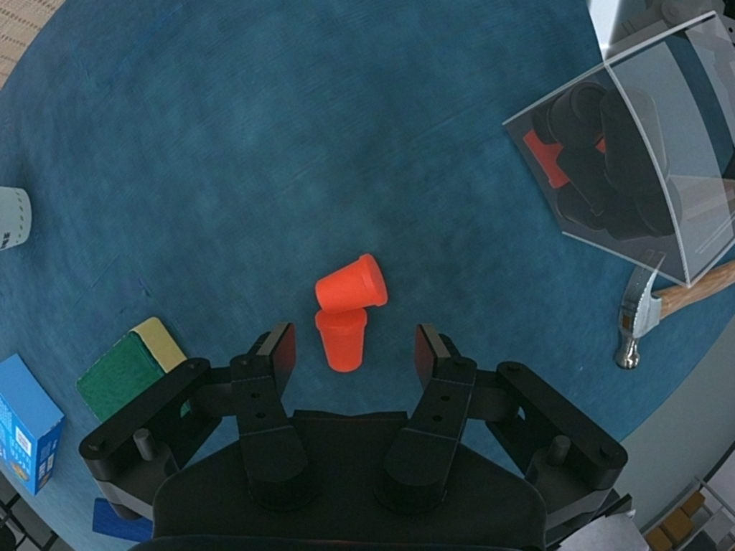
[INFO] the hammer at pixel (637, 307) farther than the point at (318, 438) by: 112 millimeters
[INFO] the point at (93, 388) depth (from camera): 171 millimeters
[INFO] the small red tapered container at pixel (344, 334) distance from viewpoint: 168 millimeters
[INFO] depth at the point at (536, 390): 85 millimeters
